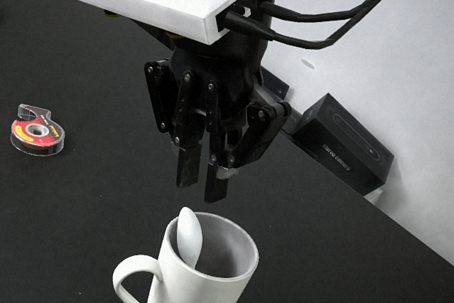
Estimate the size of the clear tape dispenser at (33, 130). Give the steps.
True span ≈ 6.9 cm
Edges: (11, 125), (64, 138)
Span in the image = √((64 - 11)² + (138 - 125)²) = 55 px
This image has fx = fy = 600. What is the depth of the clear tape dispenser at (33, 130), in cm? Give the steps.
Depth = focal length × true span / span in the image = 600 × 6.9 / 55 = 75.3 cm
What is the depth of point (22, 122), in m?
0.78
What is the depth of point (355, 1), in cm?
128.0
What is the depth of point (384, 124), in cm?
129.6
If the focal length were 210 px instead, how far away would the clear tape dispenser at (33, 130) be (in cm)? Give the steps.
Depth = focal length × true span / span in the image = 210 × 6.9 / 55 = 26.3 cm
